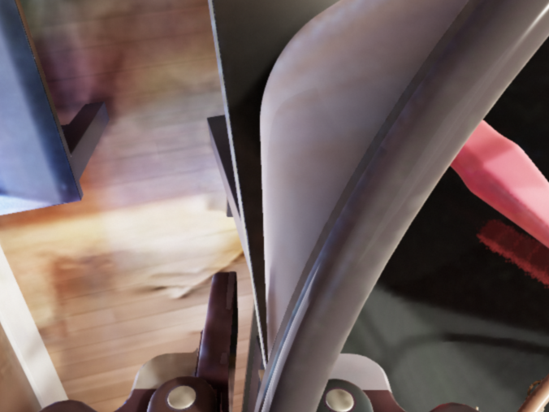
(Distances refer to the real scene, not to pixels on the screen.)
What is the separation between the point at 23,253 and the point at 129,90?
0.507 metres

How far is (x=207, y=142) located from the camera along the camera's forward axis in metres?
1.093

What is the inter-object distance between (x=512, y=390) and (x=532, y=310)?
5.4cm

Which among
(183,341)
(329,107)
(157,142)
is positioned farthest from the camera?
(183,341)

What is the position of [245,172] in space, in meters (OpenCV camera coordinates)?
(-0.022, -0.026, 0.336)

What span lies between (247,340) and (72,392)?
55.3 cm

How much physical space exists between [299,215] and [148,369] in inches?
1.74

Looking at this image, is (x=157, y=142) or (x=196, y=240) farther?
(x=196, y=240)

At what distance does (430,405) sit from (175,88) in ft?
3.060

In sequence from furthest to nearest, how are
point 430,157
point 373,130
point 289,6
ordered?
point 289,6, point 373,130, point 430,157

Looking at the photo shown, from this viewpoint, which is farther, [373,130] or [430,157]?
[373,130]

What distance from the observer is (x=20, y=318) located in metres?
1.119

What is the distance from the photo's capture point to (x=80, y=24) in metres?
0.924

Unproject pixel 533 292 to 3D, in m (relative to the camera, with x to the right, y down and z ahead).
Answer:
(0.161, 0.053, 0.276)

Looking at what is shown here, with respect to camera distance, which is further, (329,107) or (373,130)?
(329,107)

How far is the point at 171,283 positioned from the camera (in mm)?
1241

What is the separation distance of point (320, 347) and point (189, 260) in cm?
120.1

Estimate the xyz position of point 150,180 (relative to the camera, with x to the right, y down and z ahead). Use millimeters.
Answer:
(-315, -64, 1102)

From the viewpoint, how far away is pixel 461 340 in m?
0.268

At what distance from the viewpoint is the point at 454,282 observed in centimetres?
30.3

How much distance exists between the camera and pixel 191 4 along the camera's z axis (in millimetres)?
955

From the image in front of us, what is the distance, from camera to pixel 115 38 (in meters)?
0.950

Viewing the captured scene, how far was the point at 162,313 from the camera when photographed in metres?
1.277
